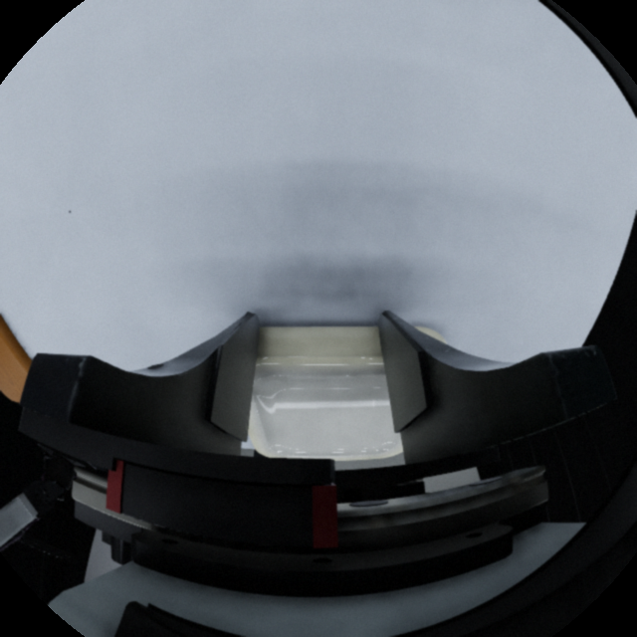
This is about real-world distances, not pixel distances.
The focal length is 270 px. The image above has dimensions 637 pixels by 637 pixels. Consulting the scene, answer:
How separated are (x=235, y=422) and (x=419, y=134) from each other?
0.480 ft

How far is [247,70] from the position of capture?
0.08 m

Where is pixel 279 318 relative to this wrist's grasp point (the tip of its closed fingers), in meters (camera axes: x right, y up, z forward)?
(-0.022, -0.005, 0.012)

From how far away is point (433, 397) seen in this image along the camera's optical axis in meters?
0.08

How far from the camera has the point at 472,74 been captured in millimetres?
72

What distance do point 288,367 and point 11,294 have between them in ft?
0.91

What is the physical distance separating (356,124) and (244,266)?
0.09 meters

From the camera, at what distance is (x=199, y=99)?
83 millimetres

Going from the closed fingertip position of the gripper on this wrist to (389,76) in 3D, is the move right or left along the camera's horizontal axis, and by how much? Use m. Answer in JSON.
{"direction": "right", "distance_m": 0.030}

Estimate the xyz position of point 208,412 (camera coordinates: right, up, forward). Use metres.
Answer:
(-0.036, -0.031, 0.081)

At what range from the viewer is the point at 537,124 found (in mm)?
81

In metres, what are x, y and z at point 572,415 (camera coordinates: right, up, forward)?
(0.039, -0.015, 0.027)

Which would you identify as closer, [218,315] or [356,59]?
[356,59]

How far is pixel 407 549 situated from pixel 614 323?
116.0 cm

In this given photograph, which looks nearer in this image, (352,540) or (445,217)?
(352,540)

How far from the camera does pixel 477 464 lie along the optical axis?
0.07 meters

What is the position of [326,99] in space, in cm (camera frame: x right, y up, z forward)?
(0.3, 9.0, 8.7)

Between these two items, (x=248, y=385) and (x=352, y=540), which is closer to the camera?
(x=352, y=540)

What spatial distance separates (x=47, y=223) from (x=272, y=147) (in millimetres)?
159

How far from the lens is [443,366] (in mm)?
74

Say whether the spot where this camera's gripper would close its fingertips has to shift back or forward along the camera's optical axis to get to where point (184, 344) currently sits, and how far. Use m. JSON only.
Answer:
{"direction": "forward", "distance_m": 0.024}

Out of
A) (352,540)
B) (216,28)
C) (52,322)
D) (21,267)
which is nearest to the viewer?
(352,540)

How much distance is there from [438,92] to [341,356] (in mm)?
141

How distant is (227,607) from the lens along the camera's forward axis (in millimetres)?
14

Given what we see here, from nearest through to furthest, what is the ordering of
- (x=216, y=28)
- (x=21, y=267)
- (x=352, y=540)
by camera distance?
(x=352, y=540) < (x=216, y=28) < (x=21, y=267)

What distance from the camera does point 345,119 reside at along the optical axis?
0.09 meters

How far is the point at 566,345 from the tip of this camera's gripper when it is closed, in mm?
228
